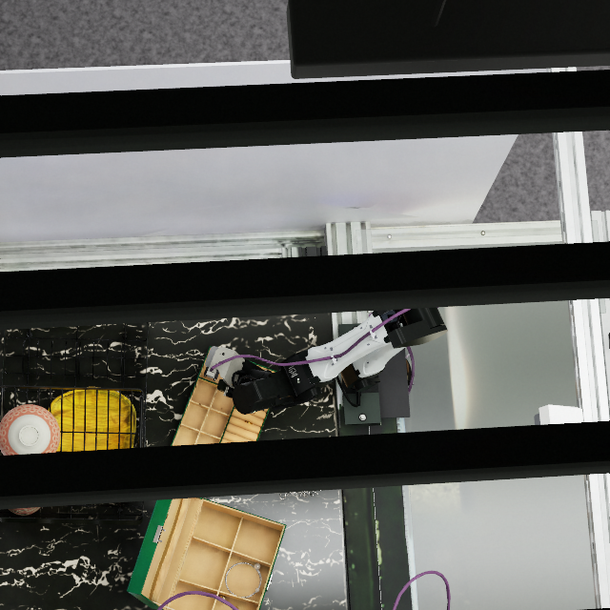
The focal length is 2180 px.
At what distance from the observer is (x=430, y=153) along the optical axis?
395.8 cm

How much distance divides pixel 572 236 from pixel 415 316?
633 mm

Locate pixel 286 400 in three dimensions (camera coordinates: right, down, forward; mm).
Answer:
(-35, 178, 4054)

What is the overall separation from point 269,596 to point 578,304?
1.127 metres

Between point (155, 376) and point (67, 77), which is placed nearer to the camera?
point (67, 77)

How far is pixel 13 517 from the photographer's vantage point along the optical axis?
4.167 m

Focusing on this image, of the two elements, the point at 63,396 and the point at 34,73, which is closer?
the point at 34,73

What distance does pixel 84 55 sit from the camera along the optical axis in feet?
17.092

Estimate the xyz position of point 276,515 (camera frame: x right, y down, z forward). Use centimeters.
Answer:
(-5.4, 40.6, 420.5)

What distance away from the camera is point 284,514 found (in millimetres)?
4207

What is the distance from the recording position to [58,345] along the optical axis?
167.55 inches

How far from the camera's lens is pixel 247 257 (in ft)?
14.270

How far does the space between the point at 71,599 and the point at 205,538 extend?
279 mm

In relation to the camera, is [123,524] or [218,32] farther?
[218,32]

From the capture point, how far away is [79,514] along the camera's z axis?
13.648 ft

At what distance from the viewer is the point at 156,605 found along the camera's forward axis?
13.230 ft

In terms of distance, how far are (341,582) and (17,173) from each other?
1004 mm
